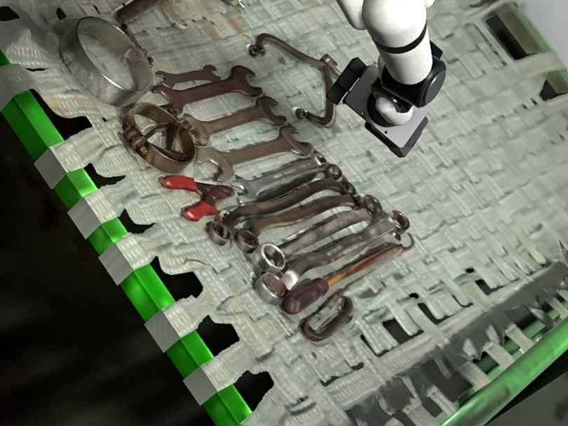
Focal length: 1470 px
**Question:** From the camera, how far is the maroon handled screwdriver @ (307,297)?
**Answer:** approximately 1.89 m

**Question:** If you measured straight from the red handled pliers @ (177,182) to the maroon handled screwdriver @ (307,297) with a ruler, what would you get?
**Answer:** approximately 0.22 m

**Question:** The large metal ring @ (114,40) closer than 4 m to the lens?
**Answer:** yep

